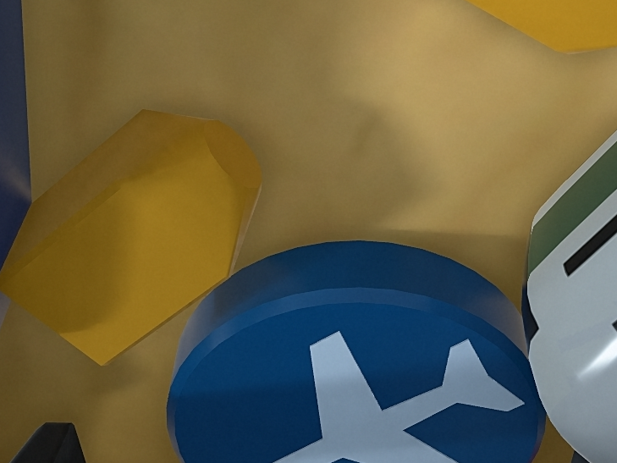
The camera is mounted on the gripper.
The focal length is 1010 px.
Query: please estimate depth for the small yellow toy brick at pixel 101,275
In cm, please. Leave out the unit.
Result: 8.8
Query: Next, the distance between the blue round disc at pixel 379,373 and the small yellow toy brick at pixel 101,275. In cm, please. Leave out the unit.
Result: 2.9
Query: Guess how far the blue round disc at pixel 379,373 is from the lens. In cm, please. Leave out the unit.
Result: 10.0
